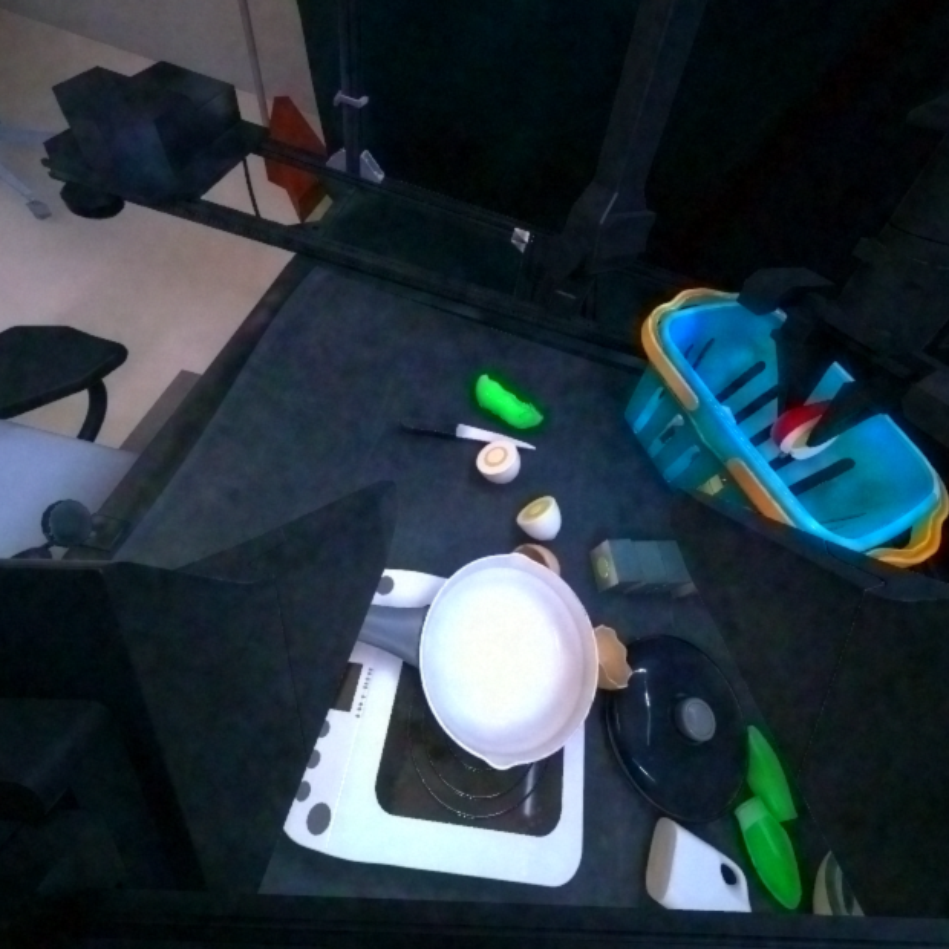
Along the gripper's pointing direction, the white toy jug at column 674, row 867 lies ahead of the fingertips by 6 centimetres.
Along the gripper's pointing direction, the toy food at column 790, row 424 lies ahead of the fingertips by 22 centimetres.
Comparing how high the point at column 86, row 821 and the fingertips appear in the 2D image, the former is lower.
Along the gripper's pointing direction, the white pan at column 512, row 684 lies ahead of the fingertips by 12 centimetres.
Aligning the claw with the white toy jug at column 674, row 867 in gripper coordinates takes 10 centimetres right and 28 centimetres down.
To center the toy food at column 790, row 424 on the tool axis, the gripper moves 21 centimetres right and 5 centimetres down.
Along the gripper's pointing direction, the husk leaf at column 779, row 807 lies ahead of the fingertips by 11 centimetres.
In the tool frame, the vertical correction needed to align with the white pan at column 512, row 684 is 20 centimetres down.
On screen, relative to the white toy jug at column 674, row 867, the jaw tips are higher.
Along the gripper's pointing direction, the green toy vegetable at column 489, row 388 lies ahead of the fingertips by 32 centimetres.
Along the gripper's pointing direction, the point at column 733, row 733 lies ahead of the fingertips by 14 centimetres.
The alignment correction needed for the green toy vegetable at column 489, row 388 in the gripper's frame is 2 centimetres left and 5 centimetres down.
